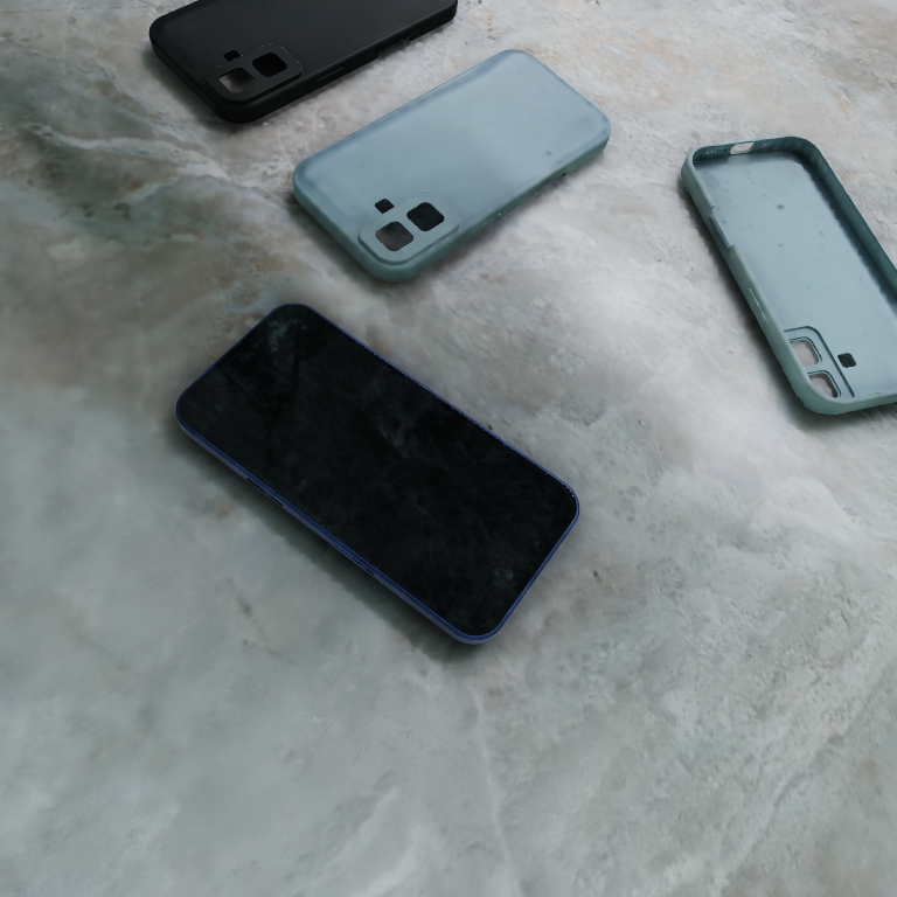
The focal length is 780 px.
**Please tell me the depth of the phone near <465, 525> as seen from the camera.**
11.0 inches.

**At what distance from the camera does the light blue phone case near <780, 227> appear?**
14.6 inches.

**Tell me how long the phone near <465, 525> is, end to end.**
5.7 inches.

